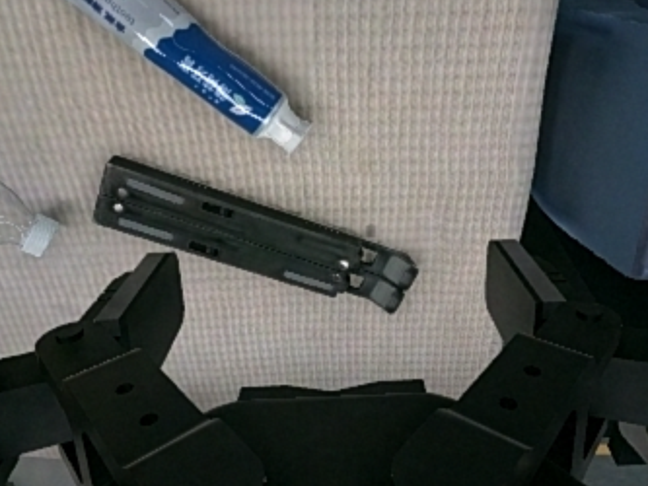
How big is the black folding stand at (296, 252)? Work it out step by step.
Physical size: about 27.3 cm
Opposite edges: (99, 187), (406, 289)
Apparent size = sqrt((406 - 99)^2 + (289 - 187)^2) = 324 px
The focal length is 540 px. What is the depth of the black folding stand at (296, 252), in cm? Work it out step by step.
Depth = focal length * physical size / apparent size = 540 * 27.3 / 324 = 45.5 cm
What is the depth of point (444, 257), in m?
0.49
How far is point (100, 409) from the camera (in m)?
0.08
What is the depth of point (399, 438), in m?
0.08
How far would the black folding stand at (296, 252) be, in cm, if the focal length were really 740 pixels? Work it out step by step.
Depth = focal length * physical size / apparent size = 740 * 27.3 / 324 = 62.4 cm
